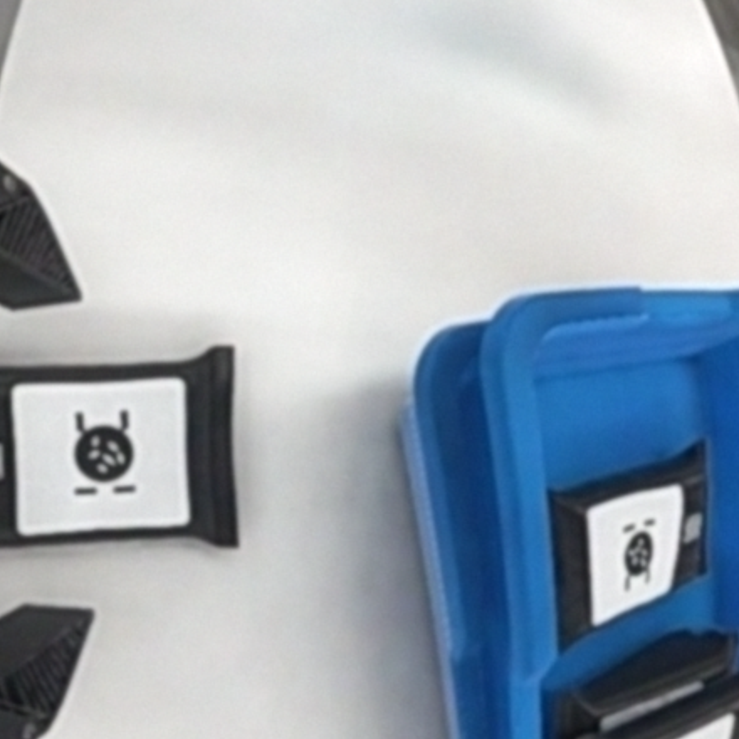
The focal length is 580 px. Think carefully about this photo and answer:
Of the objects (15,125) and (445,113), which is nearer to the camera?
(15,125)

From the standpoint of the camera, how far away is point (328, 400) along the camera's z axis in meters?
0.267

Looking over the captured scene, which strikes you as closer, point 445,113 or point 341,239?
point 341,239

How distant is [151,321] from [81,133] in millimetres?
102

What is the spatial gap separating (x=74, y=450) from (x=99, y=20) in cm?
22.7

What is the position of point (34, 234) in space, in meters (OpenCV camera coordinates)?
(-0.088, -0.040, 0.137)

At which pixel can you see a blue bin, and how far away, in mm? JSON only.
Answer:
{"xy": [429, 427], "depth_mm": 200}

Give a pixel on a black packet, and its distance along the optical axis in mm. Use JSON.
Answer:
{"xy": [71, 464], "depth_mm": 188}

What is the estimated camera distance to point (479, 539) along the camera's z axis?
220 mm

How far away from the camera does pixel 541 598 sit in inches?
6.36

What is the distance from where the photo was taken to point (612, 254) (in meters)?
0.355

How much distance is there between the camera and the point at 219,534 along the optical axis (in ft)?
0.744

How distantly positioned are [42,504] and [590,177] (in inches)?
14.30

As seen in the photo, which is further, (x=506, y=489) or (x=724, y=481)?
(x=724, y=481)

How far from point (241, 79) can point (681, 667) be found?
37.2 cm

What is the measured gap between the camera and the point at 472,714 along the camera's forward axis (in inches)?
7.93

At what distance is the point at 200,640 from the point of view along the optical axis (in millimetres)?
228

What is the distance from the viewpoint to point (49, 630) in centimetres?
13.0

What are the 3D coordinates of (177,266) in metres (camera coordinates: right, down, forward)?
(-0.084, -0.048, 0.248)
